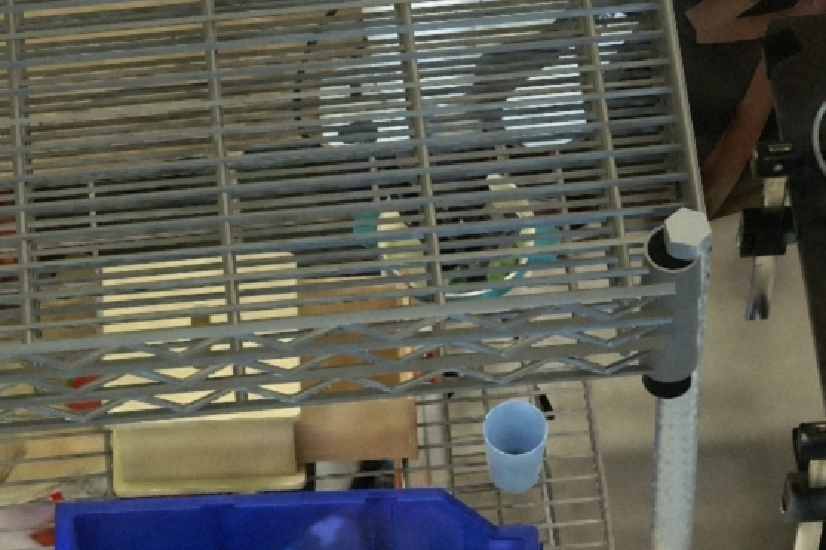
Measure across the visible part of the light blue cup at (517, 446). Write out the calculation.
Real size: about 4.5 cm
Edge pixels: (484, 446), (543, 446)
Apparent size = 543 - 484 = 59 px
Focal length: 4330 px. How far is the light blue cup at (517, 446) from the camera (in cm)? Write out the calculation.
Depth = focal length * real size / apparent size = 4330 * 4.5 / 59 = 330.3 cm
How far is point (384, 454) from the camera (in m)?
3.347
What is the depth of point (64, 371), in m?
2.392
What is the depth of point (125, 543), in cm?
322.2
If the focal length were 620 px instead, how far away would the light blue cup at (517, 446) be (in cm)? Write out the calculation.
Depth = focal length * real size / apparent size = 620 * 4.5 / 59 = 47.3 cm
